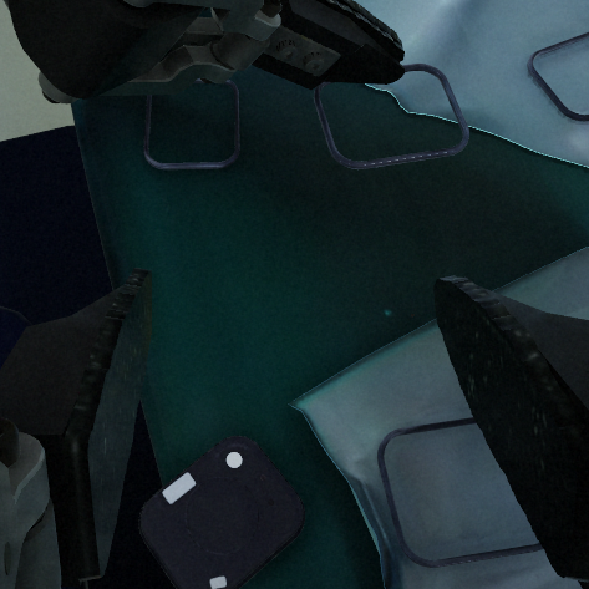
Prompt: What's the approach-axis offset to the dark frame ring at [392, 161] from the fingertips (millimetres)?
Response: 89 mm along the approach axis.

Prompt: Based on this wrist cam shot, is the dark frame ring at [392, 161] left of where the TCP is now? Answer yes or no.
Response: No.

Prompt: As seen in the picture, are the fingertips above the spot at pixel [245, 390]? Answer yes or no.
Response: Yes.

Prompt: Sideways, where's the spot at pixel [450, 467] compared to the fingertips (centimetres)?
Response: 5.0 cm to the right, roughly.

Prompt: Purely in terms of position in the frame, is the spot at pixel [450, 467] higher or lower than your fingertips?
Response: In the frame, the spot at pixel [450, 467] appears lower than the fingertips.

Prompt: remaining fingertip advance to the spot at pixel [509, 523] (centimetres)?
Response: 3.7 cm.

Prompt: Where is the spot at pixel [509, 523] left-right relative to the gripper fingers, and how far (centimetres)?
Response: Something like 6.4 cm to the right.

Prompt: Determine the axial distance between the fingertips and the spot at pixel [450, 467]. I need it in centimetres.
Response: About 4.8 cm, forward only.

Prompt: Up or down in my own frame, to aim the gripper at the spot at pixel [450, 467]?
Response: It's down in the gripper's frame.

